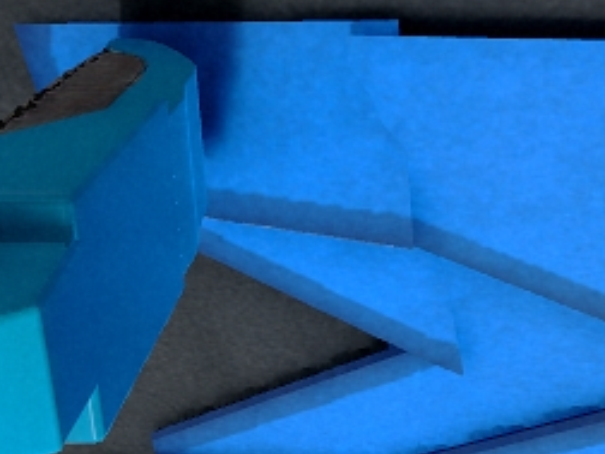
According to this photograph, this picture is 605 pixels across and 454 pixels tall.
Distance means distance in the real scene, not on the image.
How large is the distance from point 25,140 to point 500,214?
9.9 centimetres

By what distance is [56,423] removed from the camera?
0.103m

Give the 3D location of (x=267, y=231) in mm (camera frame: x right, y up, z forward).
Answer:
(-7, -1, 219)

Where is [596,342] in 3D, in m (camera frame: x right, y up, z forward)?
(0.065, -0.025, 0.212)

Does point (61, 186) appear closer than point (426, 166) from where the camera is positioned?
Yes

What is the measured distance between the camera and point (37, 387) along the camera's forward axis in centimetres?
10.1

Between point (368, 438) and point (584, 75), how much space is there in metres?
0.119

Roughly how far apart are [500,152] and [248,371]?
102mm

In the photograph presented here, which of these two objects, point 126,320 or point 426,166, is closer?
point 126,320

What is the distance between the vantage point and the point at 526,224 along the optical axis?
0.635 ft

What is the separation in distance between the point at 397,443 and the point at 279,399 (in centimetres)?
3.2

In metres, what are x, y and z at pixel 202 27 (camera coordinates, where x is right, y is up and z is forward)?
(-0.019, 0.039, 0.197)

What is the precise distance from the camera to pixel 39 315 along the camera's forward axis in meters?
0.098

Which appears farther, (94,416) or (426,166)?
(426,166)

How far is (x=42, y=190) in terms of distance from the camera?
0.109 m

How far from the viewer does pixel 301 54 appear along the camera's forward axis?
0.190m

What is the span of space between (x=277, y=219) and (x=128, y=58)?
44 millimetres

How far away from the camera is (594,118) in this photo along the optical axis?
0.176 meters

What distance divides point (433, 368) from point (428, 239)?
0.138 ft

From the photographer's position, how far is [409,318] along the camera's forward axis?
0.220 meters

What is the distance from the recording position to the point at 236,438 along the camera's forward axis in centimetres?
26.7
